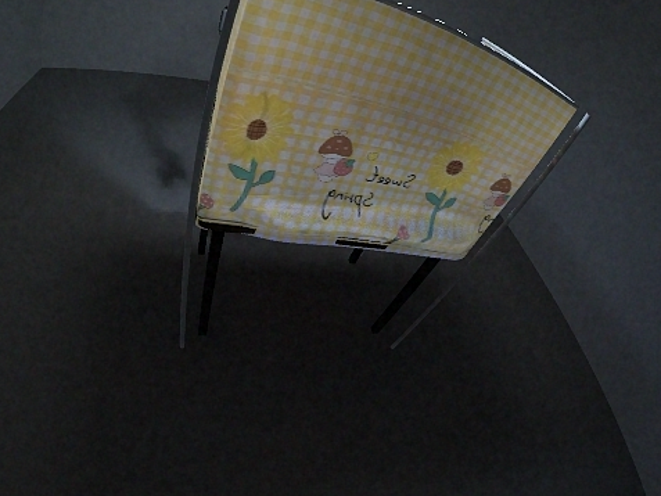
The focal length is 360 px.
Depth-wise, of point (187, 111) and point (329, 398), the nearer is point (329, 398).
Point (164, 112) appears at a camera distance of 2.6 m.
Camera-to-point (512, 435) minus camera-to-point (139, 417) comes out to 0.5 m.
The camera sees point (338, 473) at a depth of 1.3 m.
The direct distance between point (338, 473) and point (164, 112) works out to 2.7 m.
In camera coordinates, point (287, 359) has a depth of 1.6 m.
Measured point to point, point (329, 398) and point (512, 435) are 1.1 m apart.
